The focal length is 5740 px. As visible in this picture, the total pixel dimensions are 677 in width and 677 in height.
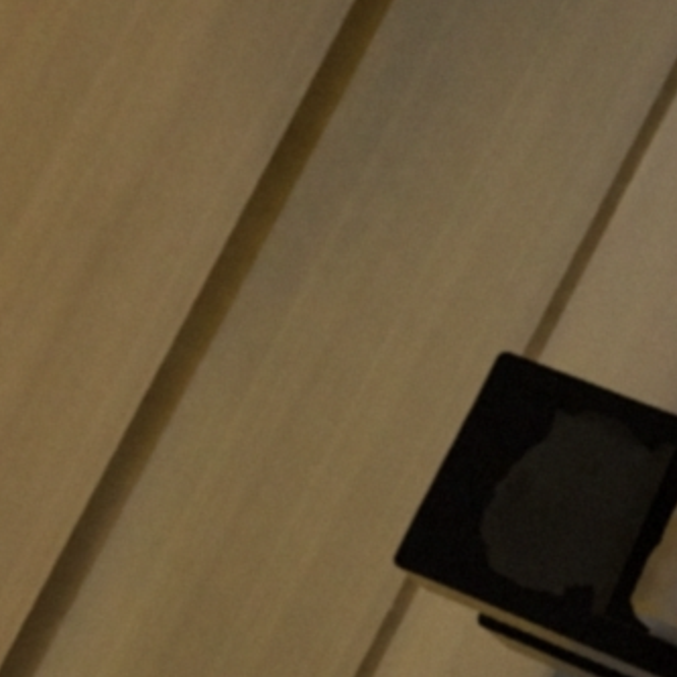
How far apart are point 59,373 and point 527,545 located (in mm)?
53

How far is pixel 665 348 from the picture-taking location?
88.8cm

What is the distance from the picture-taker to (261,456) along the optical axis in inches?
22.93

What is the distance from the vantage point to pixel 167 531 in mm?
552

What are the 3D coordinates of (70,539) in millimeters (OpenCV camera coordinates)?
(-24, 18, 524)

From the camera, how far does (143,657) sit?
57.3cm

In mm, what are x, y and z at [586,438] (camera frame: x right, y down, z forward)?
(22, 9, 503)

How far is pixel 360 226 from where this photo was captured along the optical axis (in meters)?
0.574

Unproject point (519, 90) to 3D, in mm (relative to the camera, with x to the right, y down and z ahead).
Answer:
(20, -27, 629)

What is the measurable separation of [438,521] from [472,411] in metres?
0.010

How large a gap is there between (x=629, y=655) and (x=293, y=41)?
0.060 m

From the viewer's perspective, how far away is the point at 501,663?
0.879 metres

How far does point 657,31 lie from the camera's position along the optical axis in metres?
0.710

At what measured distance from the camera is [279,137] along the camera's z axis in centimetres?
51.1

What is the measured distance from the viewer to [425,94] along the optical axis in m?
0.573
